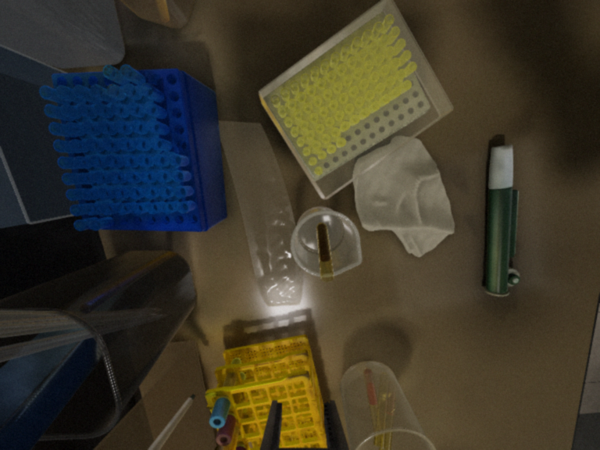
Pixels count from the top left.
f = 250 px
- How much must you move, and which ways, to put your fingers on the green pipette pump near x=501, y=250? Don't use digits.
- right: two hundred sixteen millimetres, up: one hundred five millimetres, forward: ninety-four millimetres
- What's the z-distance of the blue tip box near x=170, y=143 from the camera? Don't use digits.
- one hundred ninety-seven millimetres
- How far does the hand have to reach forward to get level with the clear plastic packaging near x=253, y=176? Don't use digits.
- eighty-eight millimetres
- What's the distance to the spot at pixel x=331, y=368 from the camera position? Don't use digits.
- three hundred twenty-one millimetres
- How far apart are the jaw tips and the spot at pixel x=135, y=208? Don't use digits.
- one hundred ninety-four millimetres
